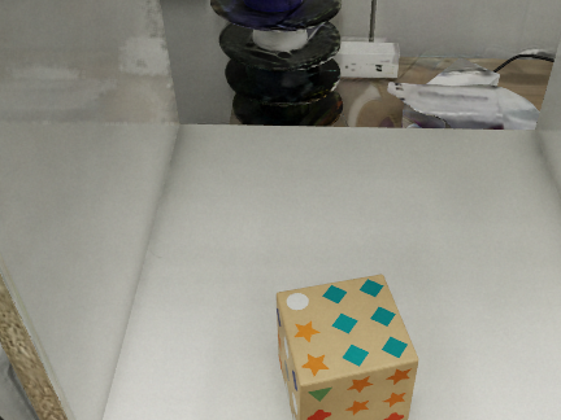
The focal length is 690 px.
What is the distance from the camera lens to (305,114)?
1237mm

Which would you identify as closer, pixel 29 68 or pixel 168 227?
pixel 29 68

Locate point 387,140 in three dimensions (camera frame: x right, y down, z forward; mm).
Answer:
(85, -54, 537)

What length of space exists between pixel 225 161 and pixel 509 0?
98.9 centimetres

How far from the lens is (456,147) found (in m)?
0.529

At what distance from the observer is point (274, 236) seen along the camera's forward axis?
45.9 centimetres

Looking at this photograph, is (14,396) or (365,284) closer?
(365,284)

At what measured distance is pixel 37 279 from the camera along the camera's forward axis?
0.913ft

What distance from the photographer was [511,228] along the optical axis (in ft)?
1.501

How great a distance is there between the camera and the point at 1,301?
257mm

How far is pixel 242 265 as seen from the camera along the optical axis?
440 mm

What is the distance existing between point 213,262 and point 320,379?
156mm

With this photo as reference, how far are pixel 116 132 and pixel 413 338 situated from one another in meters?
0.203

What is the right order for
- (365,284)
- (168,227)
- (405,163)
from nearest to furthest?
(365,284) < (168,227) < (405,163)

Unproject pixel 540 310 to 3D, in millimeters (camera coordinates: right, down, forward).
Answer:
(158, 61, 402)

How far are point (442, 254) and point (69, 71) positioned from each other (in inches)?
9.89

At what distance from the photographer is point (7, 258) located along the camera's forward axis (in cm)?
25.3
